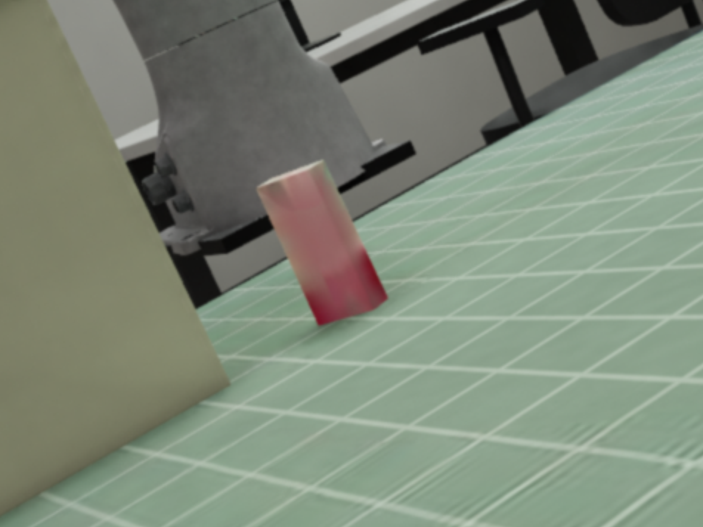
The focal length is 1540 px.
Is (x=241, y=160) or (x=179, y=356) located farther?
(x=241, y=160)

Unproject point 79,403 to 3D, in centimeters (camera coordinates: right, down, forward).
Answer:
(-11.3, 5.8, 63.6)

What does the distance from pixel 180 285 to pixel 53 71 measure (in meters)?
0.104

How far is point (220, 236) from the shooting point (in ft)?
3.579

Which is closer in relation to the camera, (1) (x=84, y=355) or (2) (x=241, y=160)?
(1) (x=84, y=355)

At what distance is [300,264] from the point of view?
0.697 m

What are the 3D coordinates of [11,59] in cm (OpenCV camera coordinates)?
(-13.9, -8.3, 62.8)

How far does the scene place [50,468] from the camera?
63.0 centimetres

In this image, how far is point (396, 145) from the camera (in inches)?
45.51

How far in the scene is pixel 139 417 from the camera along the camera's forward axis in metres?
0.647

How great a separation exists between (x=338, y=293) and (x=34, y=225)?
14.2 centimetres

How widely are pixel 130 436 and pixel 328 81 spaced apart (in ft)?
1.834

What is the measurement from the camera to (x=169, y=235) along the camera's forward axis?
1.221 metres

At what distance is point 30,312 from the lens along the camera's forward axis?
628 millimetres

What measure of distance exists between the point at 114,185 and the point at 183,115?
473 mm

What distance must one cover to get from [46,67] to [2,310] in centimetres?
10.2

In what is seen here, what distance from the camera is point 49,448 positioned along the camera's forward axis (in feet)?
2.066

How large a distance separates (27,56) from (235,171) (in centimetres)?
47.8

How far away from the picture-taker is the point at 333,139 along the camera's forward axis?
1.123 meters

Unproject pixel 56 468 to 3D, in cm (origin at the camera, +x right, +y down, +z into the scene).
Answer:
(-12.1, 8.4, 63.1)

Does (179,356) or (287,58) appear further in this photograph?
(287,58)
